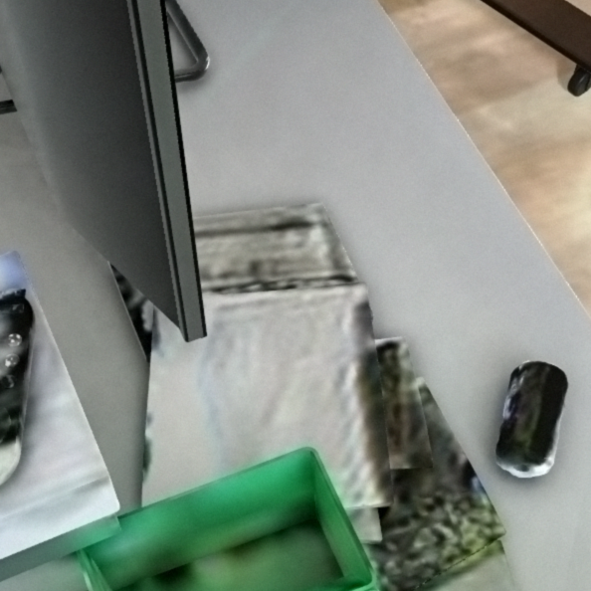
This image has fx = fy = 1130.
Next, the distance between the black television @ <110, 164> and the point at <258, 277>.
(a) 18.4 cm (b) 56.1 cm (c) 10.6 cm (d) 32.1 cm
(a)
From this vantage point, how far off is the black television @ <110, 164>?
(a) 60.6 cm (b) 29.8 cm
(a)
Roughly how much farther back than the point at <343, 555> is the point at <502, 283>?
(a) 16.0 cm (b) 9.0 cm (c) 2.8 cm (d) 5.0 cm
(a)
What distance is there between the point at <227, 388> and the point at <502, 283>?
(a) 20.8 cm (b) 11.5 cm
(a)
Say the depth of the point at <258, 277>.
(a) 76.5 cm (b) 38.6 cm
(a)
